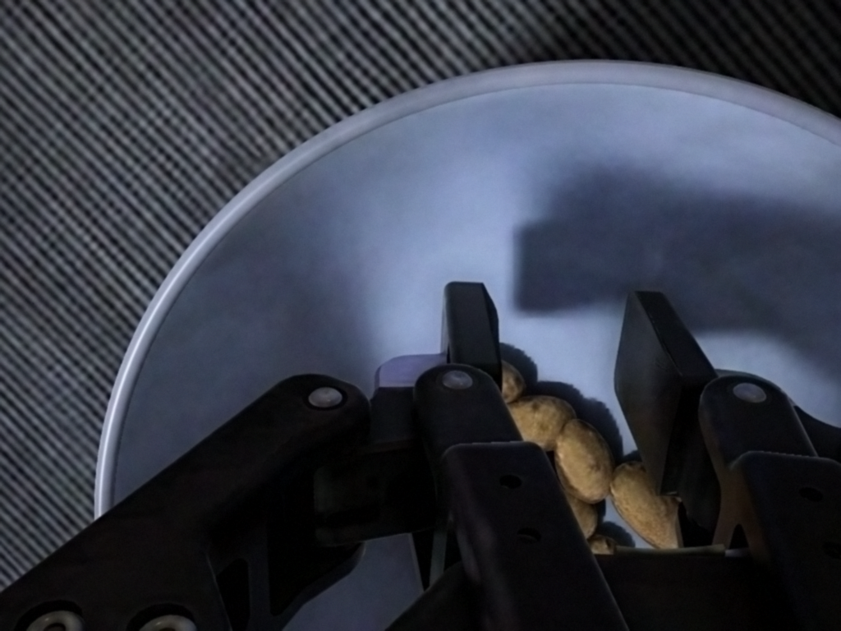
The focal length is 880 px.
Query: For the fingertips to meet pixel 51,116, what sideways, vertical and forward/back shift is required? Give it in mm. Answer in a sentence.
Result: In the end effector's own frame, reaching pixel 51,116 takes a move of 109 millimetres to the left, 30 millimetres up and 50 millimetres forward.
Query: Which lies nearer to the arm's fingertips, pixel 766,68 or pixel 4,376? Answer in a sentence.
Result: Considering pixel 766,68 and pixel 4,376, the one nearest the gripper tips turns out to be pixel 766,68.
